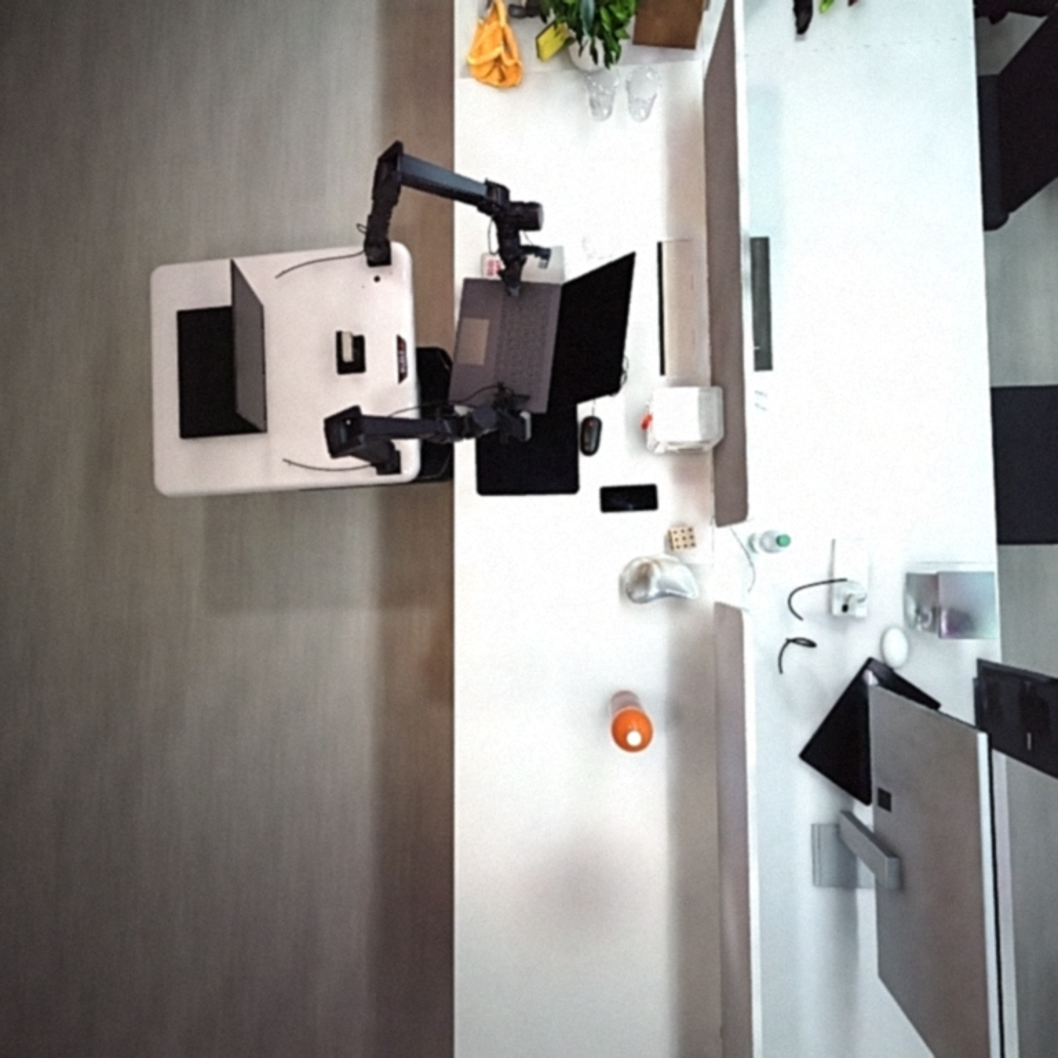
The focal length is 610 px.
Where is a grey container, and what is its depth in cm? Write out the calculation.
Location: (940, 599)
Opposite edges: (951, 572), (951, 639)
Size in the image = 639 - 572 = 67 px
Real size ≈ 15.5 cm
Distance = focal length · real size / size in the image = 610 · 15.5 / 67 = 141.1 cm
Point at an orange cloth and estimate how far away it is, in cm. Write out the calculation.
Location: (485, 62)
Opposite edges: (480, 19), (503, 87)
Size in the image = √((503 - 480)² + (87 - 19)²) = 72 px
Real size ≈ 21.3 cm
Distance = focal length · real size / size in the image = 610 · 21.3 / 72 = 180.5 cm
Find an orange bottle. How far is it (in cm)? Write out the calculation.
Location: (635, 730)
Opposite edges: (610, 731), (645, 713)
Size in the image = √((645 - 610)² + (731 - 713)²) = 39 px
Real size ≈ 9.0 cm
Distance = focal length · real size / size in the image = 610 · 9.0 / 39 = 140.8 cm
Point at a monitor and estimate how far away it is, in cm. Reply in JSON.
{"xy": [955, 879], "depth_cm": 110.8}
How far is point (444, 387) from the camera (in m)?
2.334
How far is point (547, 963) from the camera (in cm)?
160.5
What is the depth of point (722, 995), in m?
1.519
